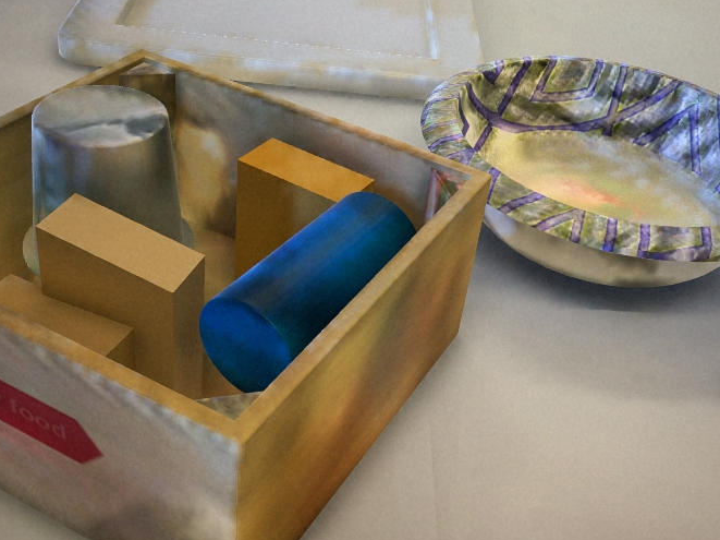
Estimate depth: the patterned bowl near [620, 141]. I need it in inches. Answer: 16.5 inches
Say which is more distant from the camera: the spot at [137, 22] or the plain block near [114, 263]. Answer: the spot at [137, 22]
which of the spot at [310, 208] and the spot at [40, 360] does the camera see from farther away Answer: the spot at [310, 208]
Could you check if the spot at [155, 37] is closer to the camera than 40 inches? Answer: yes
